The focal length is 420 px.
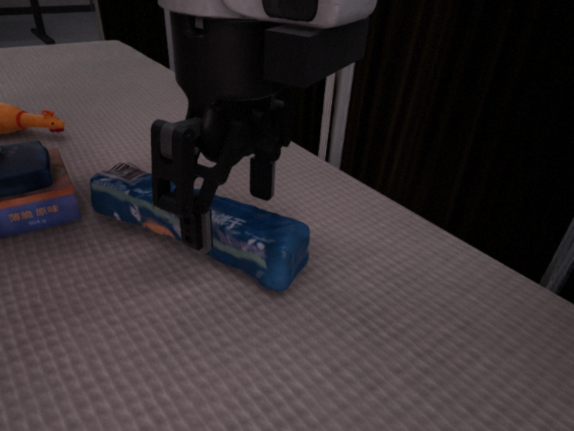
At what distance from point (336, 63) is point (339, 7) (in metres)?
0.042

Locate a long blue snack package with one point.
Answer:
(252, 244)

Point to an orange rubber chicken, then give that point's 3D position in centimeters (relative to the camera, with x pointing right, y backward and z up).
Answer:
(19, 119), at (-34.6, -54.7, 12.4)

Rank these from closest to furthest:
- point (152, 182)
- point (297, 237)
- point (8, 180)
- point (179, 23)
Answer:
point (179, 23)
point (152, 182)
point (297, 237)
point (8, 180)

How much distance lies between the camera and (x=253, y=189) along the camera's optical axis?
0.388 meters

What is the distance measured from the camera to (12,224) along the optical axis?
1.248 feet

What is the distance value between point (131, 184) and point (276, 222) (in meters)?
0.144

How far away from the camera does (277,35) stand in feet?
0.699

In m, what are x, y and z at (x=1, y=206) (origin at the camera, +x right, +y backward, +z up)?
(-0.249, -0.369, 0.007)

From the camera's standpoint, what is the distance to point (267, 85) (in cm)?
26.8

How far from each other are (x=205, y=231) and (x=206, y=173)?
0.043m

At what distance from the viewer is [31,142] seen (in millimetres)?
429

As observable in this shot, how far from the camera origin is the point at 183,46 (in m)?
0.254

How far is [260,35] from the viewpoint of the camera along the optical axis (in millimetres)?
248

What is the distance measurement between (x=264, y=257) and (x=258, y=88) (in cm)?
13.3

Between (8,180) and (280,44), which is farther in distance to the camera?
(8,180)

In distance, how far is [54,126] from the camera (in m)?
0.551

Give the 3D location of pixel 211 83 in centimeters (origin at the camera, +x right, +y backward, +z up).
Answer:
(-4.6, -25.8, 8.0)

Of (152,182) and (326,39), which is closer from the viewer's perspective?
(326,39)
